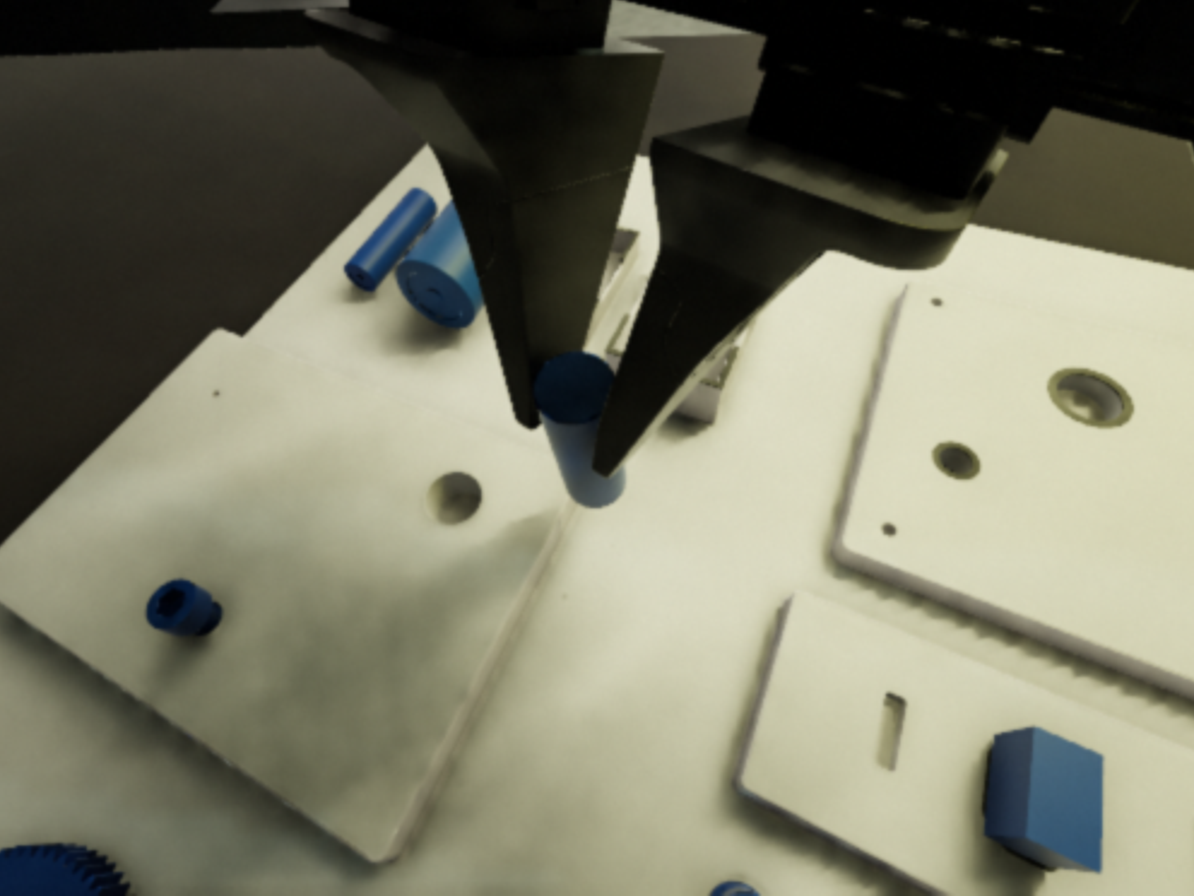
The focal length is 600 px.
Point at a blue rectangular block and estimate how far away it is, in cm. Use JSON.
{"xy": [1065, 798], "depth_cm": 11.7}
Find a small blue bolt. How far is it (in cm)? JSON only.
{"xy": [179, 612], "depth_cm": 14.9}
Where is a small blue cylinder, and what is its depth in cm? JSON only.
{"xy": [571, 439], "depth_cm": 11.7}
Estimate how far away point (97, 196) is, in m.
0.314
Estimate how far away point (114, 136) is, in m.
0.345
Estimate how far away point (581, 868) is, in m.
0.137
